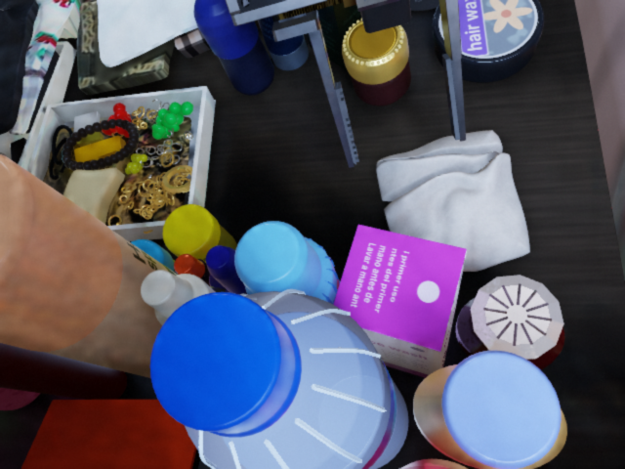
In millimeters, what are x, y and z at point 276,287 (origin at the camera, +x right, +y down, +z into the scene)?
(-15, 23, 238)

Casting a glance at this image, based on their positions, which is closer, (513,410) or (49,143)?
(513,410)

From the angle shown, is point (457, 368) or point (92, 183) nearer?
point (457, 368)

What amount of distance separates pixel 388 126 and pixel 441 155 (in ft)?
0.222

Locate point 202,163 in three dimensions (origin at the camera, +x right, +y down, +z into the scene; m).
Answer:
(-0.093, -0.060, 0.464)

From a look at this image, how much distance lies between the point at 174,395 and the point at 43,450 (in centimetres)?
15.9

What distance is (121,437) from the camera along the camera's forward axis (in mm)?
236

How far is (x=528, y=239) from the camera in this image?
39.8 centimetres

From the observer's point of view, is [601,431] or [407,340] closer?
[407,340]

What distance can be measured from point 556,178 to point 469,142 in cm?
7.0

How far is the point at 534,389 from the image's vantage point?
0.597 feet

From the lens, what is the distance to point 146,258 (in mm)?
285

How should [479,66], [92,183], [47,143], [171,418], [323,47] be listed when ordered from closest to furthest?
1. [171,418]
2. [323,47]
3. [479,66]
4. [92,183]
5. [47,143]

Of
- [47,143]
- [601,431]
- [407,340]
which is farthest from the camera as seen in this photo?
[47,143]

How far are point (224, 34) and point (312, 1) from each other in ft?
0.491

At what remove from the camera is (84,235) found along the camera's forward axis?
22.3 centimetres

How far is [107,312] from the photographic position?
242mm

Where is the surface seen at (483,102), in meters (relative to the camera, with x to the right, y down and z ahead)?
(0.140, -0.108, 0.450)

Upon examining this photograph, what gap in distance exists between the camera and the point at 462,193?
1.311 feet

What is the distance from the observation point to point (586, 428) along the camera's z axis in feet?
1.153

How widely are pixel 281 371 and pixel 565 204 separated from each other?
348mm

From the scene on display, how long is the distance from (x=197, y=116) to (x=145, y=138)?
0.168ft

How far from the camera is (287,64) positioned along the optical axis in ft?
1.620
